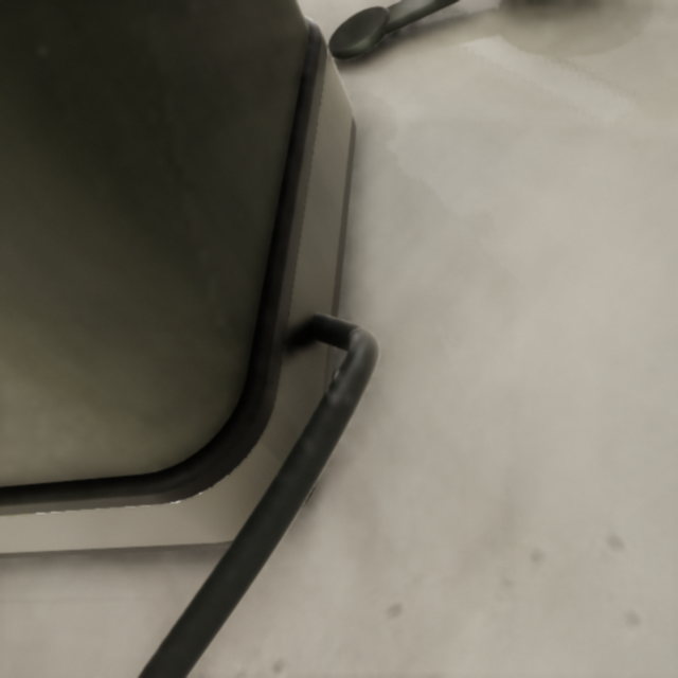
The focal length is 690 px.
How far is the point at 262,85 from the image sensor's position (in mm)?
176

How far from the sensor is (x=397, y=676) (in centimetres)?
14.0

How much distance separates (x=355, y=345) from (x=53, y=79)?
7.7cm

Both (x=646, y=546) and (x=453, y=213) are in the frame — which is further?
(x=453, y=213)

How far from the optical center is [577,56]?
230 millimetres

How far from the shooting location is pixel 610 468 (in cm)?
14.9

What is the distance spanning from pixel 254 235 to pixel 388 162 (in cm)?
9.1

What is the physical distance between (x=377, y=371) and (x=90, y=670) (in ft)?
0.335

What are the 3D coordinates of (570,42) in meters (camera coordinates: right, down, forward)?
(0.079, -0.102, 0.235)

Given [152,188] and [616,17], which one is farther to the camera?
[616,17]

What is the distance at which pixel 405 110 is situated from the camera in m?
0.247

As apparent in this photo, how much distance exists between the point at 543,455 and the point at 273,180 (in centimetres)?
9.3

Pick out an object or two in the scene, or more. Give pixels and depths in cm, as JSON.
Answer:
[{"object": "coffee scoop", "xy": [356, 32], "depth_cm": 27.7}]

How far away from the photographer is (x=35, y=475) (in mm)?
145

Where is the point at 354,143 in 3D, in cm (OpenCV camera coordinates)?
(0.5, -6.9, 24.1)

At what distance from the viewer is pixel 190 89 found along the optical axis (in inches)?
5.49

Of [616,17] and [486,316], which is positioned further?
[616,17]

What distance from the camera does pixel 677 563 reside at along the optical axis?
134 millimetres
